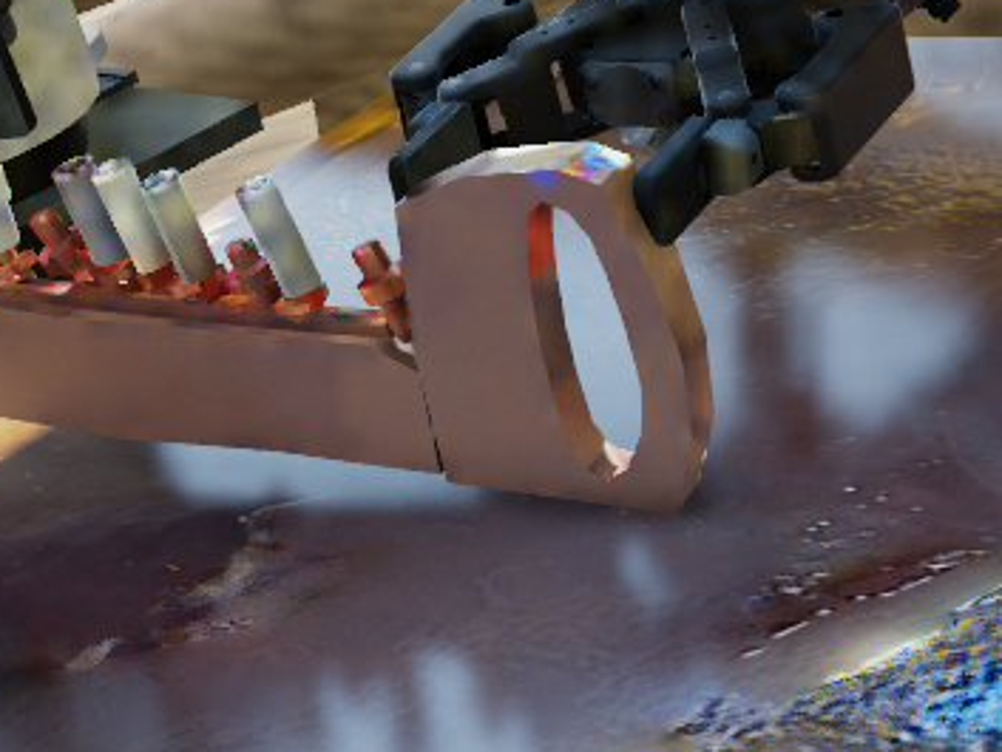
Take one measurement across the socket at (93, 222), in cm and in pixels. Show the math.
Actual span ≈ 3.3 cm
Edges: (69, 159), (109, 263)
Span in pixels = √((109 - 69)² + (263 - 159)²) = 111 px
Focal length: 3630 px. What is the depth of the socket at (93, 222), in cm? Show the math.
Distance from the camera = focal length × actual span / span in pixels = 3630 × 3.3 / 111 = 107.9 cm
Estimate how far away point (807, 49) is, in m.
1.036
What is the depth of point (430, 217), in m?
1.007
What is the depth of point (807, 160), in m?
0.993
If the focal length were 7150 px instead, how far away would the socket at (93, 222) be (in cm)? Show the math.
Distance from the camera = focal length × actual span / span in pixels = 7150 × 3.3 / 111 = 212.6 cm
